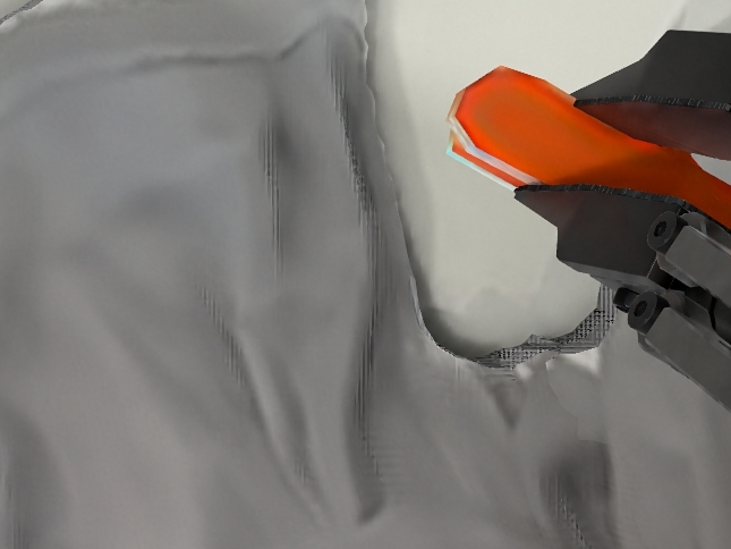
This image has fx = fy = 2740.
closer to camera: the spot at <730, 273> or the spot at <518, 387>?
The spot at <730, 273>, by the look of it.
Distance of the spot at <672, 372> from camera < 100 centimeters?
Yes
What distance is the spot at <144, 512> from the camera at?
64 centimeters.
